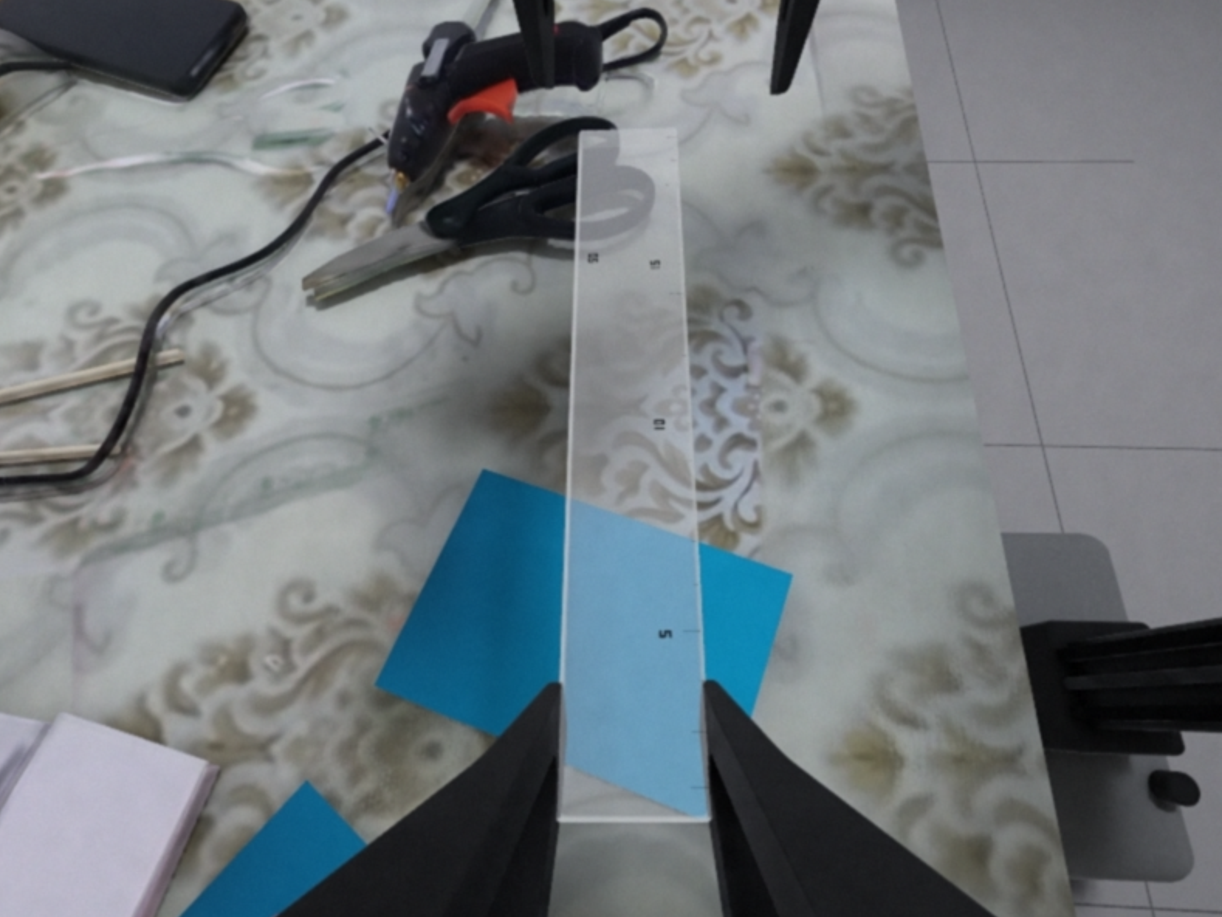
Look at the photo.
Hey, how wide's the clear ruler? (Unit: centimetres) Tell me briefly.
Side to side, the width of the clear ruler is about 3.0cm.

